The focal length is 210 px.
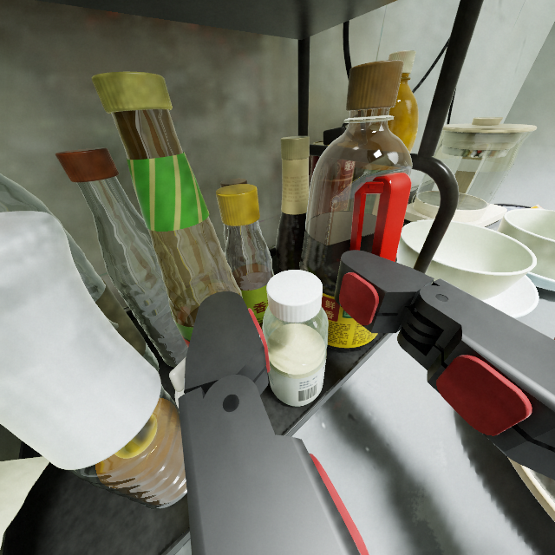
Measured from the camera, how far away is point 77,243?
8.01 inches

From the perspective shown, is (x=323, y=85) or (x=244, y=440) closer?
(x=244, y=440)

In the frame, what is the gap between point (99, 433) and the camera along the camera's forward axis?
3.43 inches

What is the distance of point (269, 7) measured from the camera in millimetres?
149

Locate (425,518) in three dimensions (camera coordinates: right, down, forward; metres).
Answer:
(0.106, 0.172, 0.153)

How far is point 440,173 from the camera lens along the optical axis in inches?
6.86

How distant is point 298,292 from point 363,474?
6.41 inches

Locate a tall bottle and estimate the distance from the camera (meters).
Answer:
(185, 214), 0.123 meters

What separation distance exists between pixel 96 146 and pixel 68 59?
53mm

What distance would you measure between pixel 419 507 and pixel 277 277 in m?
0.20

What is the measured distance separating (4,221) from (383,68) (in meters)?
0.19

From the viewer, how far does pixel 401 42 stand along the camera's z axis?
33.4 cm

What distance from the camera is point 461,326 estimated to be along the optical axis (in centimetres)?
10.1

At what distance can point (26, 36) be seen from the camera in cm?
13.9

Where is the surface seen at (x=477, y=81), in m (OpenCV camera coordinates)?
(0.515, -0.504, 0.552)

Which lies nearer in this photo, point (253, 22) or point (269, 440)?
point (269, 440)

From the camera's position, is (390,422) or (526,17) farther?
(526,17)

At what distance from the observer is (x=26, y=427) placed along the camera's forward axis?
73 millimetres
